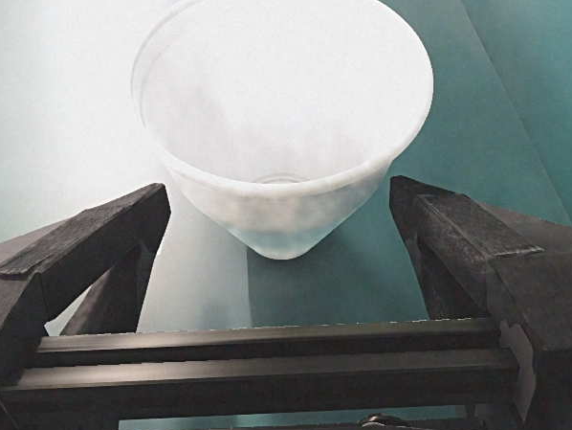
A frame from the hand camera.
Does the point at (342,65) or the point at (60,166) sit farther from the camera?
The point at (60,166).
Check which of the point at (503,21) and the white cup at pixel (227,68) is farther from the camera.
The point at (503,21).
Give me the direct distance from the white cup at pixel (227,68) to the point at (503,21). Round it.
~7 in.
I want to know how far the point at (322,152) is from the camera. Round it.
~7 in.
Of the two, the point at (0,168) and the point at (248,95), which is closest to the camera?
The point at (248,95).
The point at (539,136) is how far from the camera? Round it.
~9 in.
